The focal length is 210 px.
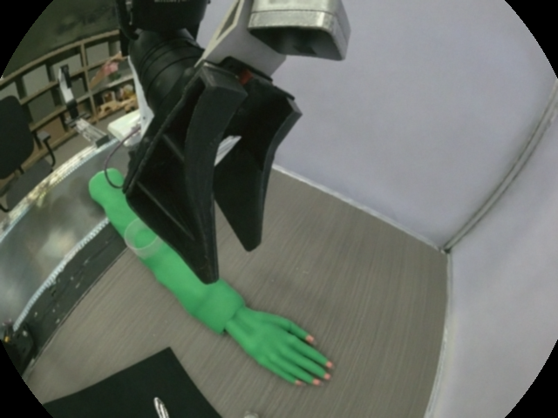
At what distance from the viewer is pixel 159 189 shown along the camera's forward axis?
0.364 feet

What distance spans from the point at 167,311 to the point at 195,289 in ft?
0.276

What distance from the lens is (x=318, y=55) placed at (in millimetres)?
92

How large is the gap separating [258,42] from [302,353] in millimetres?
368

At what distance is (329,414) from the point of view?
0.721 feet

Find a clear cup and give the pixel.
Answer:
(129, 235)

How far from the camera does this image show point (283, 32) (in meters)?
0.070

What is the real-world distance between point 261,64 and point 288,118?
0.043m

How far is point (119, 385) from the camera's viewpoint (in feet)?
0.619

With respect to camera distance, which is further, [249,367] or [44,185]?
[44,185]

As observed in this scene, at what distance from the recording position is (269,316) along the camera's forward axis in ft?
1.016

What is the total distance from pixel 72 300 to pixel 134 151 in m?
0.417

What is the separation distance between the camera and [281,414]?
218 mm

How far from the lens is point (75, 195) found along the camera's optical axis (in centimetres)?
42.4

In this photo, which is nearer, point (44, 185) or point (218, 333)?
point (218, 333)

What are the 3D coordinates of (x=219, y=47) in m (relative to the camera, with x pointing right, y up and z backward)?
(-0.028, 0.075, -0.076)

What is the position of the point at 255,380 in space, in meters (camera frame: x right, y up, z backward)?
(-0.036, -0.269, -0.254)
